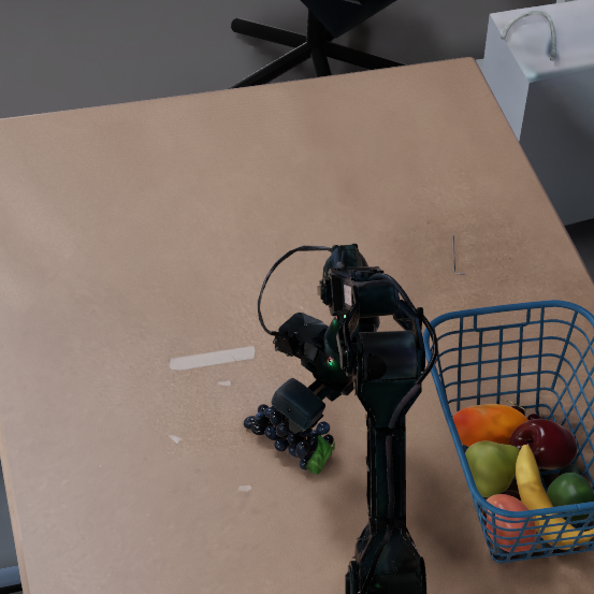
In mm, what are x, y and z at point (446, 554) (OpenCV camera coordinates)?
(193, 334, 2138)

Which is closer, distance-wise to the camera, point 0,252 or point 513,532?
point 513,532

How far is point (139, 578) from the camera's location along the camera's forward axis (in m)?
2.10

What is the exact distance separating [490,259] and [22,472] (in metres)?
0.79

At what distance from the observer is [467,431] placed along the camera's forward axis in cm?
221.9

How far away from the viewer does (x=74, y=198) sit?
259.6 cm

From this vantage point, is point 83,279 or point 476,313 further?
point 83,279

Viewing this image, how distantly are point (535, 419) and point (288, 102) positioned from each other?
0.82 m

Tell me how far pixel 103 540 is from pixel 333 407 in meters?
0.38

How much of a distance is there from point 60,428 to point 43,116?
2.211 ft

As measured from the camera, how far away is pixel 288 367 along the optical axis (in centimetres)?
235.8

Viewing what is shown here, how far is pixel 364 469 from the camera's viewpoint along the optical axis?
7.324 ft

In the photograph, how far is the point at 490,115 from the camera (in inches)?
109.16

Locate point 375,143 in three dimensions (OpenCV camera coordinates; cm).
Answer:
(12.9, -25.2, 271.2)

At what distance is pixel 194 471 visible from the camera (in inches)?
87.49

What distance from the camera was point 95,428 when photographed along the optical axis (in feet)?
7.45

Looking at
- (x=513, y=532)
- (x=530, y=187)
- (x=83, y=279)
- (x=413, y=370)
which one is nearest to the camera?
(x=413, y=370)
